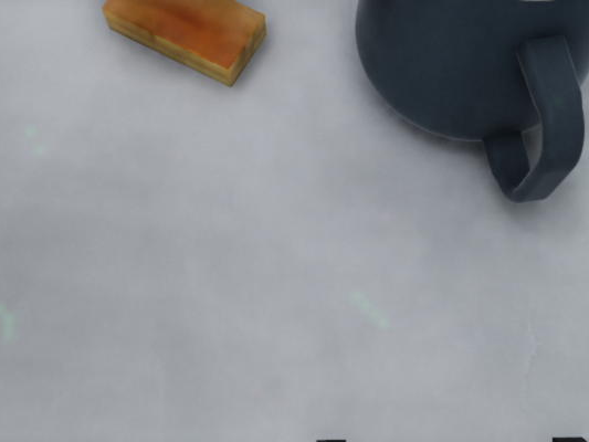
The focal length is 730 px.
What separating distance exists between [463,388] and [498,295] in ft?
0.119

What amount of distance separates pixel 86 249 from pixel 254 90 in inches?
3.56

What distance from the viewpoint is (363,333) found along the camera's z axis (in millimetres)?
259

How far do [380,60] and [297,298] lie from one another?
0.299 ft

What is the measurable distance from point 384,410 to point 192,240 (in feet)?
0.303

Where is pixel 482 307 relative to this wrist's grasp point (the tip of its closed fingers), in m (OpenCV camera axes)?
(0.027, -0.035, 0.071)

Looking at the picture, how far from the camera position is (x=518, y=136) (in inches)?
10.53

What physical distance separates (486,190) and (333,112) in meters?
0.067

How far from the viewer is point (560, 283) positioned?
0.265 m

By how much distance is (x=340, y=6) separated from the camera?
307 millimetres

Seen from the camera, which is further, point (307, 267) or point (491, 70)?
point (307, 267)

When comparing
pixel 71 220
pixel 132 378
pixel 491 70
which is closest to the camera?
pixel 491 70

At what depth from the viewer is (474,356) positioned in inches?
10.08

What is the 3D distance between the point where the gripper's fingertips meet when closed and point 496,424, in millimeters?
63

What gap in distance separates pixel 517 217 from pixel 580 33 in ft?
0.245

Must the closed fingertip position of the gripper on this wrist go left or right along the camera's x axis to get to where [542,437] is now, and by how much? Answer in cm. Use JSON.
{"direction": "right", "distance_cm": 4.3}

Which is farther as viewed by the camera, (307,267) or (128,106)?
(128,106)

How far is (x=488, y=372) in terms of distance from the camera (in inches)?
10.00

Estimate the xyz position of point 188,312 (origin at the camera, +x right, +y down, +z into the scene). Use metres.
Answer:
(-0.038, 0.033, 0.263)

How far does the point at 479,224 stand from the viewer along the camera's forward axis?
0.895ft

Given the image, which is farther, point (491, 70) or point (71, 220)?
point (71, 220)

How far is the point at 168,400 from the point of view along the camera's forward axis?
252 mm

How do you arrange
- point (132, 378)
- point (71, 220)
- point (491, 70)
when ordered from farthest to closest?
1. point (71, 220)
2. point (132, 378)
3. point (491, 70)

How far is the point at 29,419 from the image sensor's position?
250 millimetres

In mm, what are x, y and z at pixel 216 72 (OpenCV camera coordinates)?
(-31, -58, 288)

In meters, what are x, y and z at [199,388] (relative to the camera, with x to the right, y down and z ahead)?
(-0.033, 0.058, 0.253)
